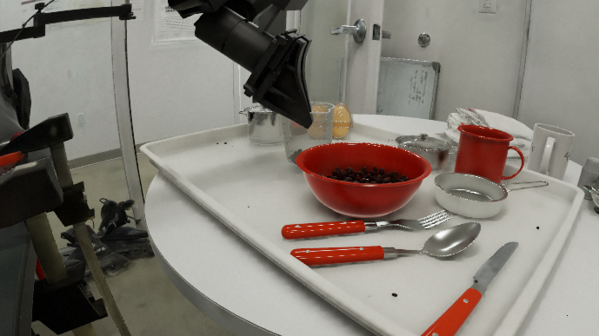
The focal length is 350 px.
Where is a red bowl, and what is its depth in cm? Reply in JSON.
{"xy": [349, 153], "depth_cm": 48.0}
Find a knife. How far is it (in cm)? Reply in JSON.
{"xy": [458, 308], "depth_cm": 24.9}
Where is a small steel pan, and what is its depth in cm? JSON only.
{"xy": [473, 201], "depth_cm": 39.9}
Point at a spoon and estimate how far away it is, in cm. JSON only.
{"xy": [455, 234], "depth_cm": 35.1}
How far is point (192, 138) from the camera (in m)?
0.626
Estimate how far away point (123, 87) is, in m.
1.339
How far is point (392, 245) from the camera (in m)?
0.350
